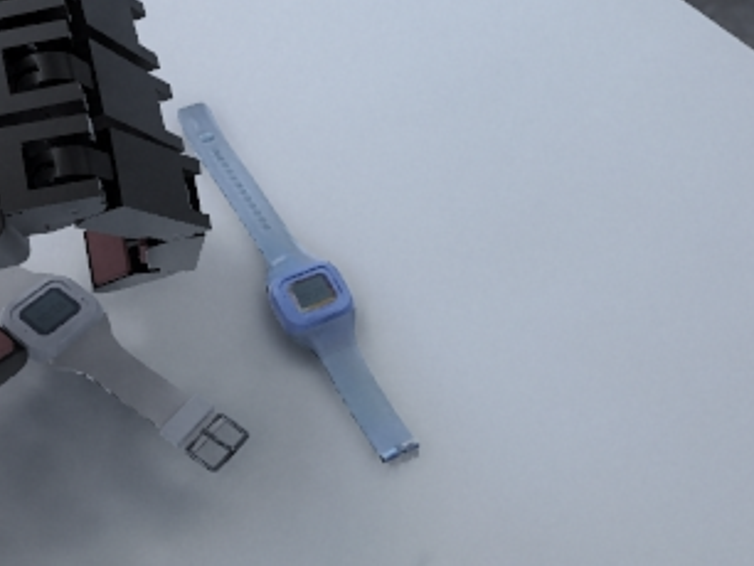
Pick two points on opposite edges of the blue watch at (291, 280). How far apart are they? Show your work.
Actual span ≈ 3.2 cm
Edges: (268, 292), (330, 262)
Apparent span = √((330 - 268)² + (292 - 262)²) = 69 px
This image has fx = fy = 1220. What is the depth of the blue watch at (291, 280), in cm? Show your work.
Depth = focal length · actual span / apparent span = 1220 · 3.2 / 69 = 56.6 cm
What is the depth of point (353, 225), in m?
0.591
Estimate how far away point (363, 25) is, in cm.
68.4
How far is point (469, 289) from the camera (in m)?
0.577
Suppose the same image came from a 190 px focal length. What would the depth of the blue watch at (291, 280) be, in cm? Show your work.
Depth = focal length · actual span / apparent span = 190 · 3.2 / 69 = 8.8 cm
